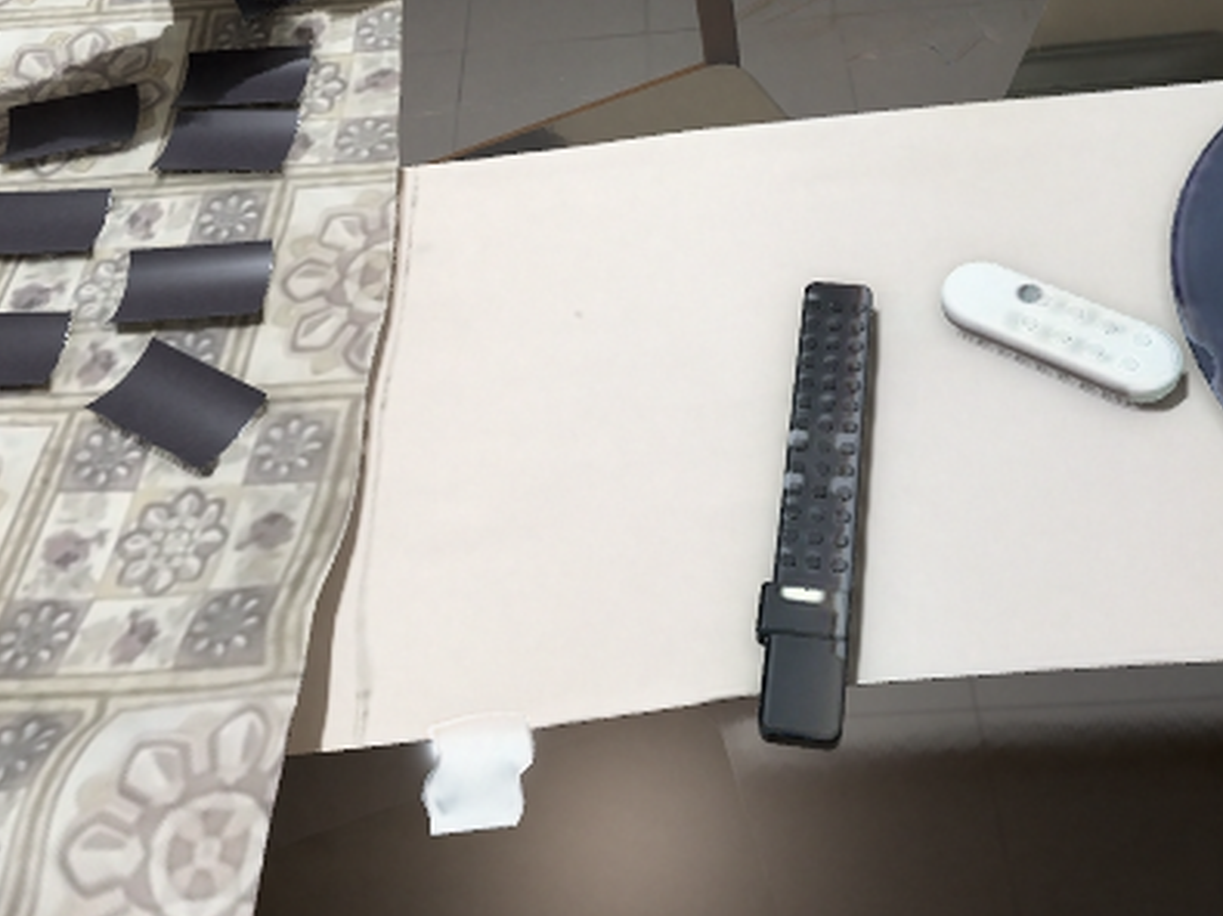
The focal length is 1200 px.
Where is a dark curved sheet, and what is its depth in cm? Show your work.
Pixel: (66, 122)
Endpoints: (9, 134), (139, 110)
Size in the image = √((139 − 9)² + (134 − 110)²) = 132 px
Actual size ≈ 8.0 cm
Distance from the camera = focal length × actual size / size in the image = 1200 × 8.0 / 132 = 72.7 cm
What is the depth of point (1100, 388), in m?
0.55
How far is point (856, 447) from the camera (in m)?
0.54
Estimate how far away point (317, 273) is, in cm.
64.4
